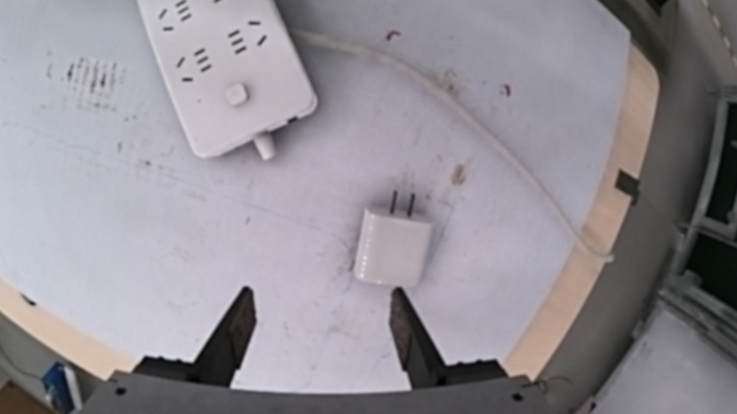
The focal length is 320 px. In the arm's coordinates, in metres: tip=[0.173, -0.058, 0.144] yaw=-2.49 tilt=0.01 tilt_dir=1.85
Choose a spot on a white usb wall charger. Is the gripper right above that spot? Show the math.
White usb wall charger: at (401, 257)
Where the gripper would land: (324, 263)
Gap right in the image: about 0.052 m
Gap up in the image: about 0.016 m
Image right, in the arm's axes = (cos(yaw), sin(yaw)) = (cos(-2.49), sin(-2.49)) = (-0.795, -0.606)
Image up, in the arm's axes = (-sin(yaw), cos(yaw)) = (0.606, -0.795)
Move = gap right * image right + gap up * image up = 0.052 * (-0.795, -0.606) + 0.016 * (0.606, -0.795) = (-0.032, -0.044) m
Goal = tip + move = (0.173, -0.058) + (-0.032, -0.044) = (0.141, -0.102) m
Length of the move = sqrt((-0.032)^2 + (-0.044)^2) = 0.054 m
Lined up (within 0.02 m)? 0.054 >= 0.02, so no
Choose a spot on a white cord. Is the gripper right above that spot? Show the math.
White cord: at (427, 84)
Where the gripper would land: (324, 263)
Gap right in the image: about 0.072 m
Gap up in the image: about 0.134 m
Image right, in the arm's axes = (cos(yaw), sin(yaw)) = (cos(-2.49), sin(-2.49)) = (-0.795, -0.606)
Image up, in the arm's axes = (-sin(yaw), cos(yaw)) = (0.606, -0.795)
Move = gap right * image right + gap up * image up = 0.072 * (-0.795, -0.606) + 0.134 * (0.606, -0.795) = (0.024, -0.150) m
Goal = tip + move = (0.173, -0.058) + (0.024, -0.150) = (0.197, -0.208) m
Length of the move = sqrt(0.024^2 + (-0.150)^2) = 0.152 m
Lined up (within 0.02 m)? 0.152 >= 0.02, so no
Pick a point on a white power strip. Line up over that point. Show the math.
White power strip: at (238, 60)
Where the gripper would land: (324, 263)
Gap right in the image: about -0.052 m
Gap up in the image: about 0.146 m
Image right, in the arm's axes = (cos(yaw), sin(yaw)) = (cos(-2.49), sin(-2.49)) = (-0.795, -0.606)
Image up, in the arm's axes = (-sin(yaw), cos(yaw)) = (0.606, -0.795)
Move = gap right * image right + gap up * image up = -0.052 * (-0.795, -0.606) + 0.146 * (0.606, -0.795) = (0.130, -0.085) m
Goal = tip + move = (0.173, -0.058) + (0.130, -0.085) = (0.303, -0.143) m
Length of the move = sqrt(0.130^2 + (-0.085)^2) = 0.155 m
Lined up to begin with (within 0.02 m)? 0.155 >= 0.02, so no
